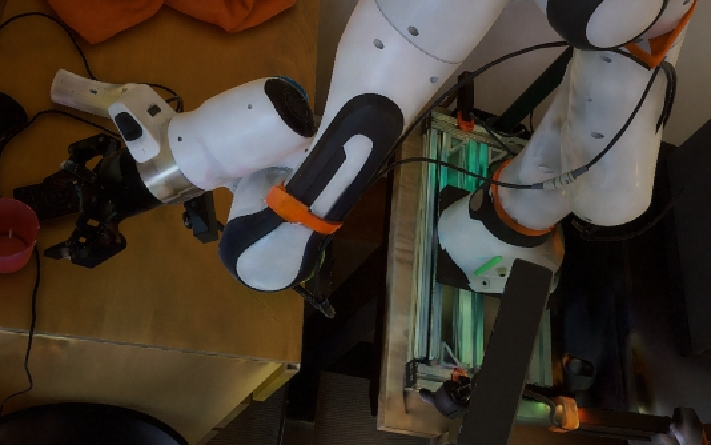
Work out how far the red cup at (8, 229) is from the camera's viewpoint. In cm, please. Number only.
94.9
So how far away from us is the white fan remote control at (92, 104) in this picture, in cm? Number only.
105.6
Can you tell how far the black alarm clock at (3, 117) is from the camera, in cm? Number only.
98.3
